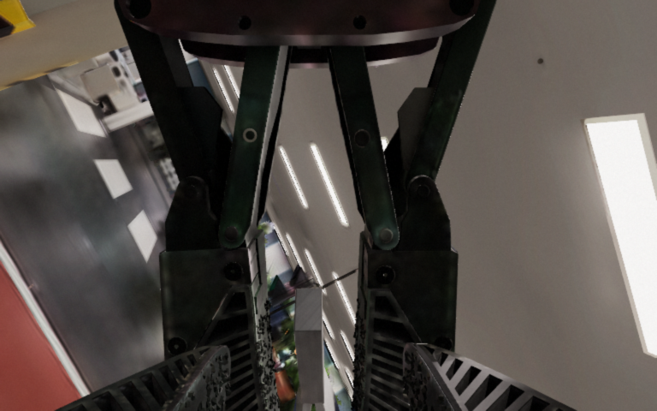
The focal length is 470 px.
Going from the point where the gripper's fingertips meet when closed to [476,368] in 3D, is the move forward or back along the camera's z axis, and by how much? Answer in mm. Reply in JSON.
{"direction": "back", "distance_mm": 18}

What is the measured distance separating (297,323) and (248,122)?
5.2 centimetres

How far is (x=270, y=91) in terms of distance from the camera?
114 mm

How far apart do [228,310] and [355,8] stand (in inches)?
3.23

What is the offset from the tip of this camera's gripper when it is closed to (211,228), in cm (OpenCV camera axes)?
(-2.8, -2.5, 2.6)

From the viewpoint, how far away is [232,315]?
0.406ft

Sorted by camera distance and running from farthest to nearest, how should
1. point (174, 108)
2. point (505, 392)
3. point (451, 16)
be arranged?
1. point (174, 108)
2. point (451, 16)
3. point (505, 392)

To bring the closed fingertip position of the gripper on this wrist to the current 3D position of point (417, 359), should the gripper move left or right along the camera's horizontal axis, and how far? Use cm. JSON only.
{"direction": "right", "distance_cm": 1.8}

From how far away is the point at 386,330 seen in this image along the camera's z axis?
0.421 feet

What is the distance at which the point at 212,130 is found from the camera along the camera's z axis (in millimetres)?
122

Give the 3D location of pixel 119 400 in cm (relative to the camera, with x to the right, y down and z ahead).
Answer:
(-3.1, 2.9, 7.0)

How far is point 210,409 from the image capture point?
82 millimetres

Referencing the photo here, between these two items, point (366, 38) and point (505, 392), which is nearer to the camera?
point (505, 392)

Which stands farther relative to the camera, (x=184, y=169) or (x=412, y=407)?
(x=184, y=169)

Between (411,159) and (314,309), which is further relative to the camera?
(411,159)

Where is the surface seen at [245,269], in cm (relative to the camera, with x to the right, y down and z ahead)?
(-2.2, 1.7, 12.3)

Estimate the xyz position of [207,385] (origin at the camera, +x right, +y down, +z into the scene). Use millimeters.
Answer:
(-21, 31, 81)

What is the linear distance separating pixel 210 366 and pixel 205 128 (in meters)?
0.064

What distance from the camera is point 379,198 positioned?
0.118 metres

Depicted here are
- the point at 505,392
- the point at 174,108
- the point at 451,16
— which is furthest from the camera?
the point at 174,108

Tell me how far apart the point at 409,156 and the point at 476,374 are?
2.42 inches

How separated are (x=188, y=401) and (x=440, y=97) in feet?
0.295

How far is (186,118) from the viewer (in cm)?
12.0

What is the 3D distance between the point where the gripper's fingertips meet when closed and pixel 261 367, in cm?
3.8

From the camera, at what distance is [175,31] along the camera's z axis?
0.101 metres

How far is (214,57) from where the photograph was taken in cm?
13.9

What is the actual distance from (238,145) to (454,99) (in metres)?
0.056
